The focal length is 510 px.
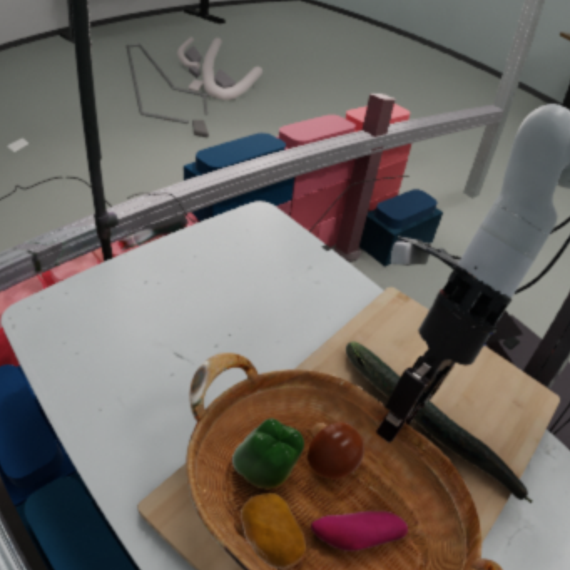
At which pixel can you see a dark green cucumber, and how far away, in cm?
[447,437], 63.4 cm

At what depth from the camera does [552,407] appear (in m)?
0.717

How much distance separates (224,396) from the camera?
1.945 feet

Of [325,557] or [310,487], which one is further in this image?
[310,487]

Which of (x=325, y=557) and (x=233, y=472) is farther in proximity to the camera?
(x=233, y=472)

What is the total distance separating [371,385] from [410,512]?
0.204 m

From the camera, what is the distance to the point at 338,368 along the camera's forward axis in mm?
739

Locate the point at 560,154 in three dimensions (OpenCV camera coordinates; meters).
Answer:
(0.265, -0.134, 0.436)

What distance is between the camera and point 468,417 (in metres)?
0.692

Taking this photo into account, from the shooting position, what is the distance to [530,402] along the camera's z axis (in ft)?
2.365

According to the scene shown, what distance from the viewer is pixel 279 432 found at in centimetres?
55.0

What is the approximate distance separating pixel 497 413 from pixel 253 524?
41.3 centimetres

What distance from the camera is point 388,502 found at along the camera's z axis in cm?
57.7

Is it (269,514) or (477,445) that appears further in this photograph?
(477,445)

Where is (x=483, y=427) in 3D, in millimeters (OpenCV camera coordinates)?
(290, 202, 680)

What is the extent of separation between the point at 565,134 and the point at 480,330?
222 millimetres

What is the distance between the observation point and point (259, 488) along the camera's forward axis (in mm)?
577

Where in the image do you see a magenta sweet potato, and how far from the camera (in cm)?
[360,532], 51.0 cm

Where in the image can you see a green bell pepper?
[261, 452]

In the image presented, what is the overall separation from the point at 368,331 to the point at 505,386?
23.8 centimetres

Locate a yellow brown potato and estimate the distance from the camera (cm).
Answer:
(285, 539), 48.4 cm
